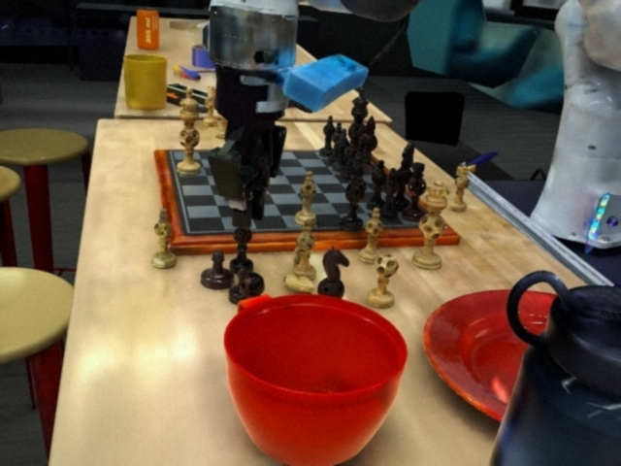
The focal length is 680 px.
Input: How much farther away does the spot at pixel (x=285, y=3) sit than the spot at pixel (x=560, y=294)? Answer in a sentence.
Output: My estimate is 33.8 cm.
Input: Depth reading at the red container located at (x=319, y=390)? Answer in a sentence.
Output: Its depth is about 58.2 cm.
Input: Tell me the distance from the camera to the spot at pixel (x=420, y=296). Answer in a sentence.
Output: That's 75.4 cm.
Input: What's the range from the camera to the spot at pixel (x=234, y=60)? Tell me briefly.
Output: Somewhere near 64.3 cm.
